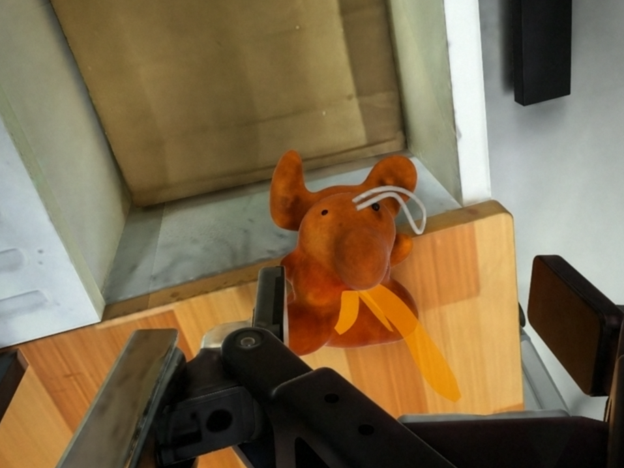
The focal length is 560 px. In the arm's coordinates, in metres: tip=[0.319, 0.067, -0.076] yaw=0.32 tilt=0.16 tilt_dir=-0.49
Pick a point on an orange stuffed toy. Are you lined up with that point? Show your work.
Orange stuffed toy: pixel (335, 287)
Going straight down, the gripper lands at: (386, 243)
Offset right in the picture ≈ -0.018 m
Offset up in the picture ≈ -0.014 m
Picture right, in the arm's axes = (cos(yaw), sin(yaw)) = (cos(0.32), sin(0.32)) = (0.949, 0.315)
Picture up, in the arm's axes = (-sin(yaw), cos(yaw)) = (-0.315, 0.949)
Move = offset right × picture right + offset up × picture up = -0.018 × (0.949, 0.315) + (-0.014) × (-0.315, 0.949) = (-0.013, -0.019) m
Goal = tip + move = (0.319, 0.067) + (-0.013, -0.019) = (0.306, 0.048) m
Distance to move = √((-0.013)² + (-0.019)²) = 0.023 m
Lined up (within 0.02 m)? 0.023 ≥ 0.02, so no
